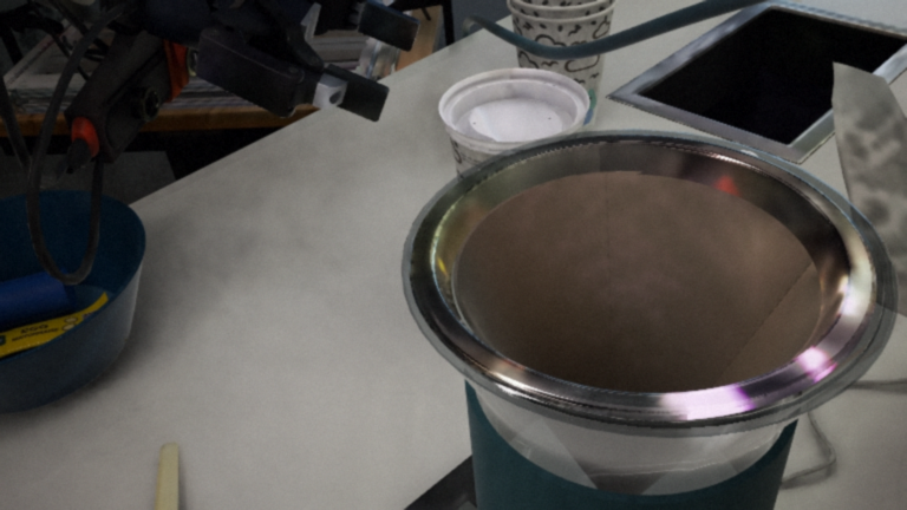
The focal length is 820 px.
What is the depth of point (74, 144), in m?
0.472
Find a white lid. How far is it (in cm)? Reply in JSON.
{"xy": [533, 102], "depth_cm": 54.2}
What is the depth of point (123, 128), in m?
0.504
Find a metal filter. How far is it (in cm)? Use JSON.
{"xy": [637, 301], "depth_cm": 24.6}
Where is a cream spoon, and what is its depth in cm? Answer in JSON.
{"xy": [168, 468], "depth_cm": 45.5}
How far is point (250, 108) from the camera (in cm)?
102.0
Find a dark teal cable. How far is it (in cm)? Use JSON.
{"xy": [644, 31], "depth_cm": 42.0}
